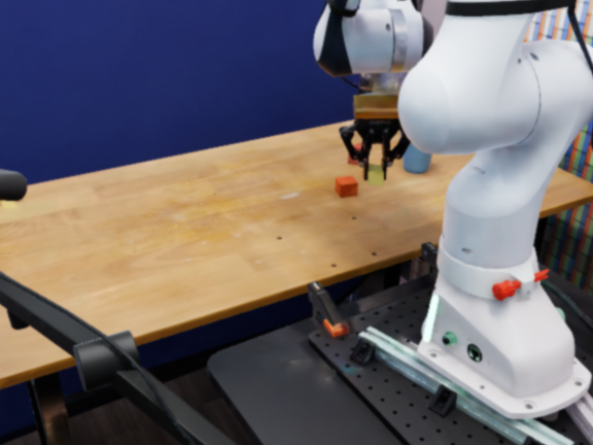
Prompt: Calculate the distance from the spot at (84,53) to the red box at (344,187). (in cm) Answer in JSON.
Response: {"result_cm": 69}

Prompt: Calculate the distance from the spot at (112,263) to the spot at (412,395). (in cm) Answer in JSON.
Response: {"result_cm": 57}

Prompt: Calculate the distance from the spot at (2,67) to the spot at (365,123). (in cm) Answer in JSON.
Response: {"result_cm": 83}

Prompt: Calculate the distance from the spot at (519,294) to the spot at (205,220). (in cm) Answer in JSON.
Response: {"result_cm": 67}

